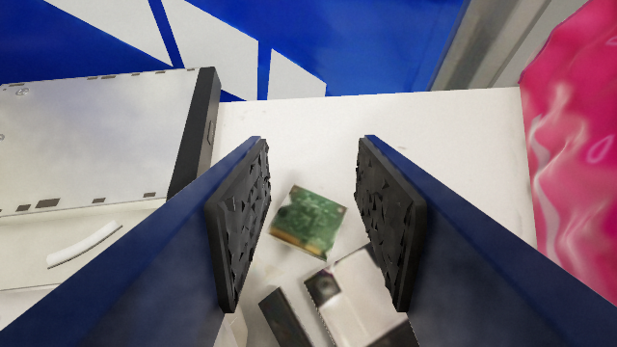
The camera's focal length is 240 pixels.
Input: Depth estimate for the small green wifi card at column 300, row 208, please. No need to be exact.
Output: That's 11cm.
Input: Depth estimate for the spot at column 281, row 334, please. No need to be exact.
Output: That's 8cm.
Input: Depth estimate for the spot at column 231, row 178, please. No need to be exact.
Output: That's 5cm.
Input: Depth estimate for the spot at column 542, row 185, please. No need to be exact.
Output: That's 10cm.
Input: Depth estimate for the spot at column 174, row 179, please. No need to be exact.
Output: That's 11cm.
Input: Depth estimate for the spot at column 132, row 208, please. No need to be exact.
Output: That's 11cm.
